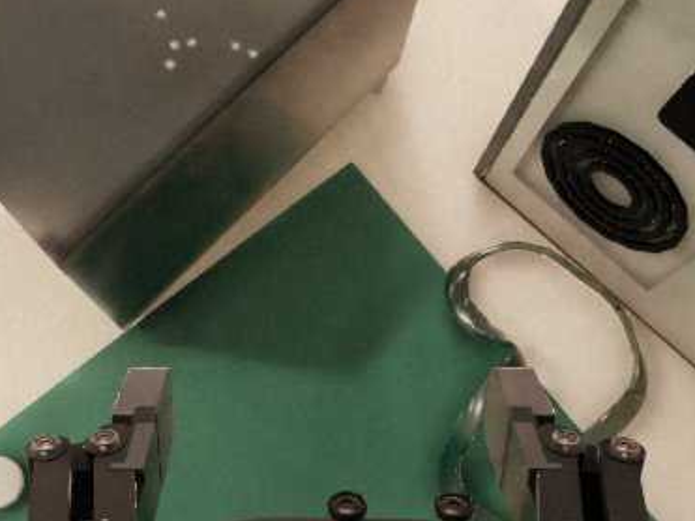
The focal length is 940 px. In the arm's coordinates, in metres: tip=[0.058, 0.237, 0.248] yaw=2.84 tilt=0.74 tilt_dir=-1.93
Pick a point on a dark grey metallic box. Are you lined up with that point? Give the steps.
Dark grey metallic box: pixel (229, 53)
Going straight down, the gripper lands at: (294, 475)
Offset right in the image ~ -0.025 m
Offset up in the image ~ 0.117 m
Image right, in the arm's axes = (cos(yaw), sin(yaw)) = (cos(2.84), sin(2.84)) = (-0.955, 0.297)
Image up, in the arm's axes = (-sin(yaw), cos(yaw)) = (-0.297, -0.955)
Move = offset right * image right + offset up * image up = -0.025 * (-0.955, 0.297) + 0.117 * (-0.297, -0.955) = (-0.011, -0.119) m
New position = tip + move = (0.058, 0.237) + (-0.011, -0.119) = (0.047, 0.118) m
Length of the move = sqrt((-0.011)**2 + (-0.119)**2) = 0.120 m
Lined up (within 0.02 m)? 0.120 >= 0.02, so no
